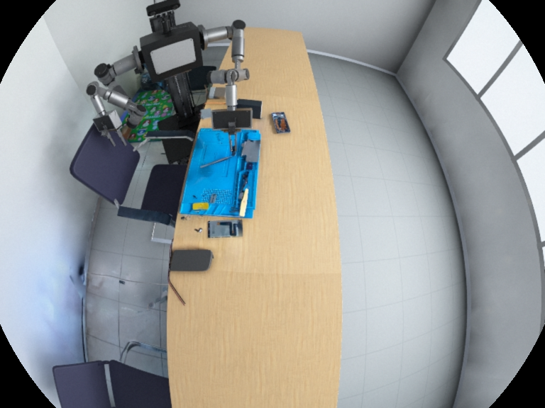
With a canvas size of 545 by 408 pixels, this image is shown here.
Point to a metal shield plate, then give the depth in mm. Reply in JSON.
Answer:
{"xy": [251, 149], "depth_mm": 901}

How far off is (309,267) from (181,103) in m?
1.409

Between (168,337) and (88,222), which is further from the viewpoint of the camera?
(88,222)

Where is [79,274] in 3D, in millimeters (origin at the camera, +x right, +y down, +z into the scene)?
(-1624, 595, 1112)

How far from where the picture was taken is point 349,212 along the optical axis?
5.481 feet

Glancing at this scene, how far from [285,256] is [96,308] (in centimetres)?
171.4

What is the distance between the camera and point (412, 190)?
1849 mm

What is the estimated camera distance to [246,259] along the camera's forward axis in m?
0.730

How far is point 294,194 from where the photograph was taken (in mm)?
851

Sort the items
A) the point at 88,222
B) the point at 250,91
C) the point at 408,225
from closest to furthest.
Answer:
the point at 250,91 < the point at 88,222 < the point at 408,225

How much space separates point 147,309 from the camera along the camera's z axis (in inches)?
47.52

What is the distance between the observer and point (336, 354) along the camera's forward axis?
611 millimetres

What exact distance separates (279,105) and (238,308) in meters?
1.023

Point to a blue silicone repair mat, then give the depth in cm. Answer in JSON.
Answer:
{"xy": [215, 183], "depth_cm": 83.3}

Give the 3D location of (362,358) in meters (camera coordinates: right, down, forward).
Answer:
(0.720, 1.229, 1.198)

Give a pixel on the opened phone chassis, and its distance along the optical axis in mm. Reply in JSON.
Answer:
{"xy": [280, 125], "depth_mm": 988}

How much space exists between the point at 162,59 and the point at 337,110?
78.72 inches

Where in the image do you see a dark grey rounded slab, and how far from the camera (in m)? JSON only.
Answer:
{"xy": [204, 258], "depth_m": 0.698}

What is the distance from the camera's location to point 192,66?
0.851 meters

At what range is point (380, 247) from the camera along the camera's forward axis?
1.574m

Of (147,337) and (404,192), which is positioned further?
(404,192)
